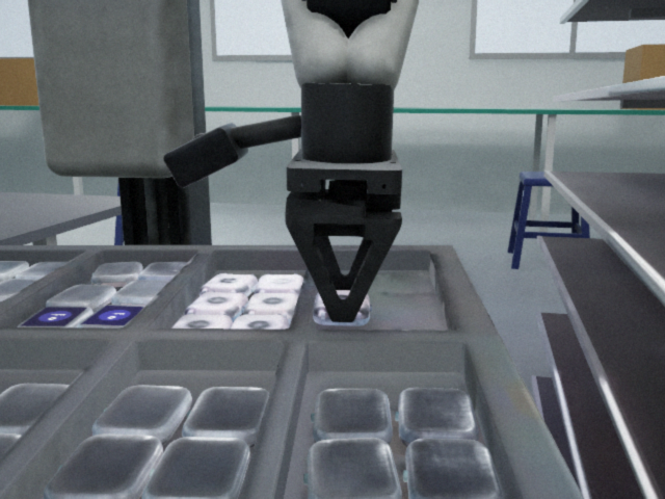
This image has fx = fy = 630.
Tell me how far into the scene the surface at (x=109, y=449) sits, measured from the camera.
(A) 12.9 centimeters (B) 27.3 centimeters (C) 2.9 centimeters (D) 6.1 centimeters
(B) 27.3 centimeters
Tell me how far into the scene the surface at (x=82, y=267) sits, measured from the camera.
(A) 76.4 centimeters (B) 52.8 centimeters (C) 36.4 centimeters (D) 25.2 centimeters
(B) 52.8 centimeters
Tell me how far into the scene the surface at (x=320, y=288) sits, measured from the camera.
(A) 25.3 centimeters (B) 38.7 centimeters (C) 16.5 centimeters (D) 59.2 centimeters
(B) 38.7 centimeters
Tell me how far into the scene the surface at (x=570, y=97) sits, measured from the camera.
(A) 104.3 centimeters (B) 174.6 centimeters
(A) 104.3 centimeters
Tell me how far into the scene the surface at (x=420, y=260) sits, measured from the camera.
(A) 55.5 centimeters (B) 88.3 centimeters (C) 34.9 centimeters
(A) 55.5 centimeters
